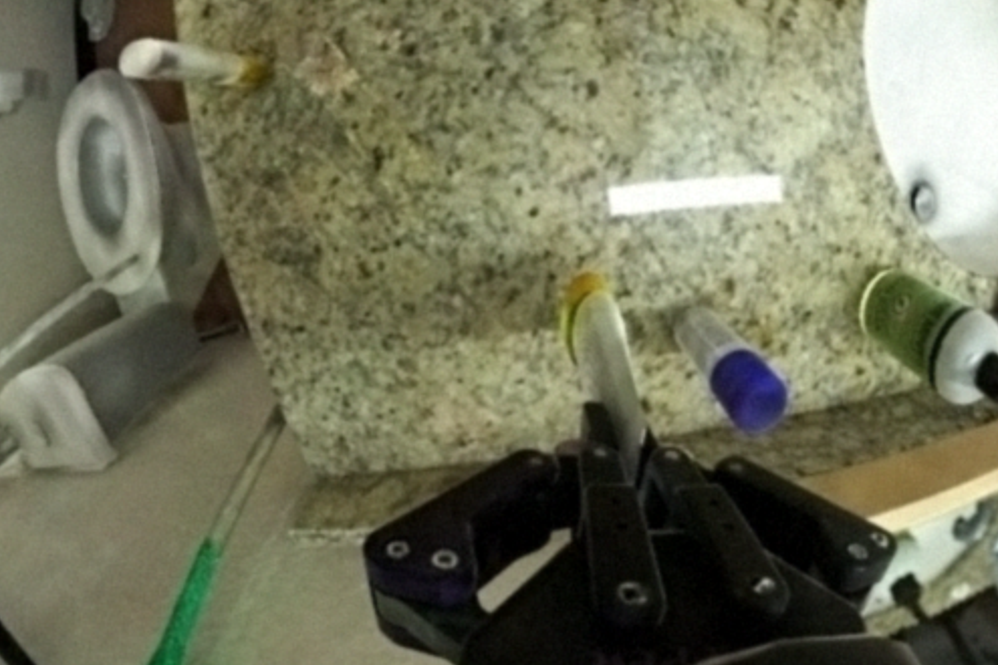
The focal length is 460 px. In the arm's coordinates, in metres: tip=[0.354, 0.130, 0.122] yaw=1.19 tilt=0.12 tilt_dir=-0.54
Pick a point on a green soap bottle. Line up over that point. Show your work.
Green soap bottle: at (944, 327)
Where the gripper would land: (588, 338)
Offset right in the image ≈ 0.237 m
Offset up in the image ≈ 0.042 m
Image right, in the arm's axes = (cos(yaw), sin(yaw)) = (cos(1.19), sin(1.19)) = (0.372, 0.928)
Image up, in the arm's axes = (-sin(yaw), cos(yaw)) = (-0.928, 0.372)
Move = offset right * image right + offset up * image up = 0.237 * (0.372, 0.928) + 0.042 * (-0.928, 0.372) = (0.049, 0.236) m
Goal = tip + move = (0.354, 0.130) + (0.049, 0.236) = (0.403, 0.366) m
Distance to move = sqrt(0.049^2 + 0.236^2) = 0.241 m
Already lined up (within 0.02 m)? 0.241 >= 0.02, so no
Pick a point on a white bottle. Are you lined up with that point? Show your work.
White bottle: at (164, 67)
Where the gripper would land: (588, 338)
Offset right in the image ≈ -0.237 m
Offset up in the image ≈ 0.161 m
Image right, in the arm's axes = (cos(yaw), sin(yaw)) = (cos(1.19), sin(1.19)) = (0.372, 0.928)
Image up, in the arm's axes = (-sin(yaw), cos(yaw)) = (-0.928, 0.372)
Move = offset right * image right + offset up * image up = -0.237 * (0.372, 0.928) + 0.161 * (-0.928, 0.372) = (-0.238, -0.160) m
Goal = tip + move = (0.354, 0.130) + (-0.238, -0.160) = (0.116, -0.030) m
Distance to move = sqrt((-0.238)^2 + (-0.160)^2) = 0.287 m
Lined up (within 0.02 m)? 0.287 >= 0.02, so no
